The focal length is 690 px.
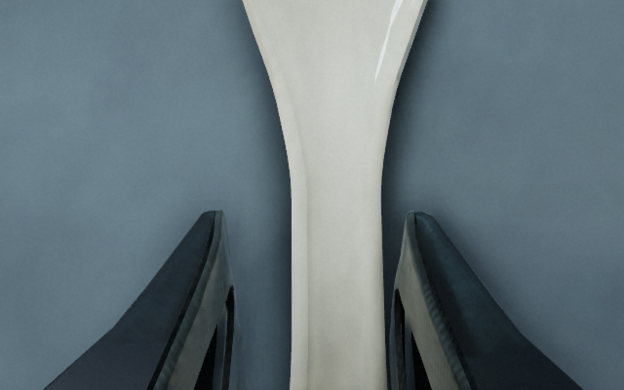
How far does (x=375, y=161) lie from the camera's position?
0.367ft

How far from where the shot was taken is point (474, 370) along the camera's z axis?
7.2cm

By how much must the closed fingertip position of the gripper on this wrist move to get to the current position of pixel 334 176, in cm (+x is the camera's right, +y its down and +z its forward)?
(0.4, -1.1, 0.1)

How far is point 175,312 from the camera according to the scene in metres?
0.082

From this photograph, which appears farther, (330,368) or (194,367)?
(330,368)

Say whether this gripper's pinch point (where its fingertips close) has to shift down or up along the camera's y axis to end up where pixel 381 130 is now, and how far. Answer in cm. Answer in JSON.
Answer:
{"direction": "up", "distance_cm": 1.9}

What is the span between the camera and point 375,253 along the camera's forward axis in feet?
0.357

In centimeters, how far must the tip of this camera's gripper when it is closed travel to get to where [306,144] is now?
1.6

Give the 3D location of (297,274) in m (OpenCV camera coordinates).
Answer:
(-0.002, 0.012, 0.107)

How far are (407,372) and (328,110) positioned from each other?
0.045 m

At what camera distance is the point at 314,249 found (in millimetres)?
109

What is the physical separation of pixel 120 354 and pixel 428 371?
1.44 inches

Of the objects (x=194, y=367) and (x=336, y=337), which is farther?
(x=336, y=337)

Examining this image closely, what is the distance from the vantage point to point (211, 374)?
10.3 centimetres

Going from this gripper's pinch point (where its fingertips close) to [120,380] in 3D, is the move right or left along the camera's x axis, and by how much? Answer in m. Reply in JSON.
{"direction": "left", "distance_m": 0.019}

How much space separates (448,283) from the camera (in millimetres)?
89

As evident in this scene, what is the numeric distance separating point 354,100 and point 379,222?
0.072 feet

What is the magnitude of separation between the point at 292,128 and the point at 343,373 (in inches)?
1.56

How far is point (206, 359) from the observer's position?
10.4 centimetres

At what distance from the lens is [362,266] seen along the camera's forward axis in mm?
109

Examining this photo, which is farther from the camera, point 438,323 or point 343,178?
point 343,178

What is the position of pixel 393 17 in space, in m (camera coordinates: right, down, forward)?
(0.014, -0.031, 0.121)

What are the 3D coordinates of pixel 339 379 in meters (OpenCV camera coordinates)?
(0.004, 0.028, 0.106)
